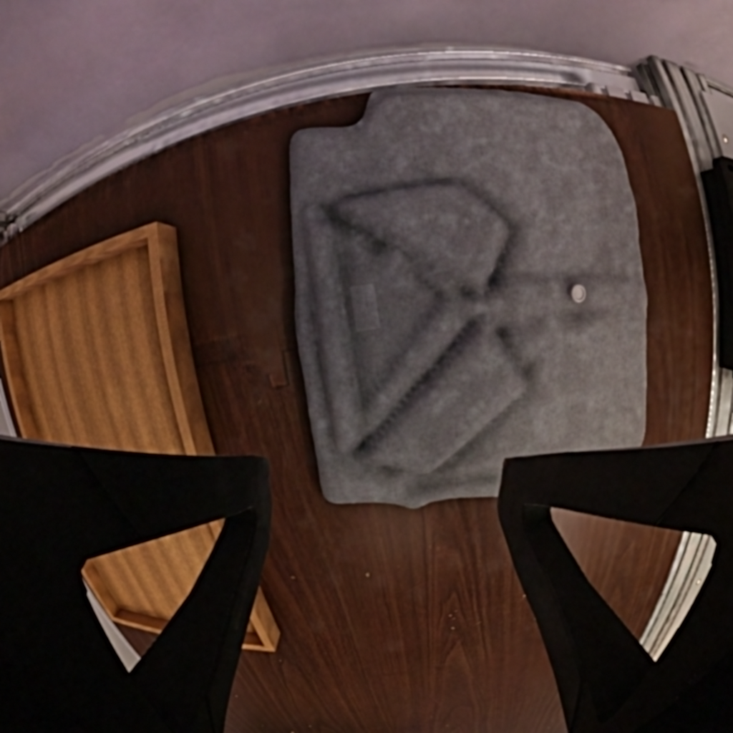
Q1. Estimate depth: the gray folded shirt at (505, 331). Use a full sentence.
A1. The range from the camera to the gray folded shirt at (505, 331) is 204 millimeters.

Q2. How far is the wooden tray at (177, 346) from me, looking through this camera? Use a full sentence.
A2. The wooden tray at (177, 346) is at a depth of 210 millimeters.

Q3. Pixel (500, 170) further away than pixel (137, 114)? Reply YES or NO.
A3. NO

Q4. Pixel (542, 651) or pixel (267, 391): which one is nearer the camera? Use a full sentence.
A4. Measured from the camera, the closer of pixel (542, 651) and pixel (267, 391) is pixel (267, 391).

